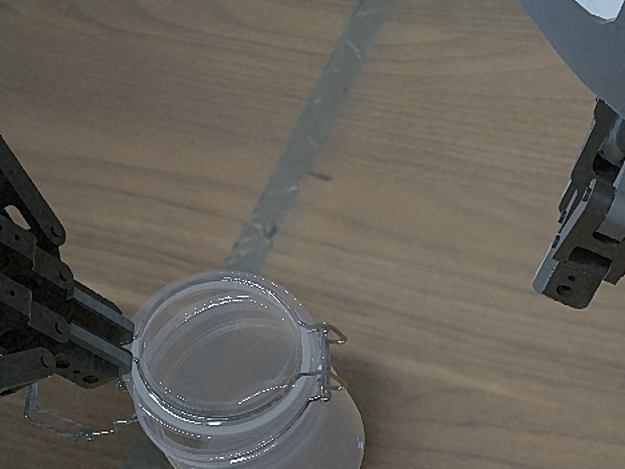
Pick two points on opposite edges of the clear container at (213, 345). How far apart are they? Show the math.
Real span ≈ 9.1 cm
Edge pixels: (173, 467), (271, 279)
Apparent span = sqrt((271 - 173)^2 + (467 - 279)^2) = 212 px
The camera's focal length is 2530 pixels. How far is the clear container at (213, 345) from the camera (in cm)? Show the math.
Depth = focal length * real span / apparent span = 2530 * 9.1 / 212 = 108.6 cm
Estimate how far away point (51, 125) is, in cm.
126.0
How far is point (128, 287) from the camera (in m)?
1.190
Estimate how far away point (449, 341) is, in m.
1.117
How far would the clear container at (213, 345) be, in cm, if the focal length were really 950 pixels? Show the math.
Depth = focal length * real span / apparent span = 950 * 9.1 / 212 = 40.8 cm
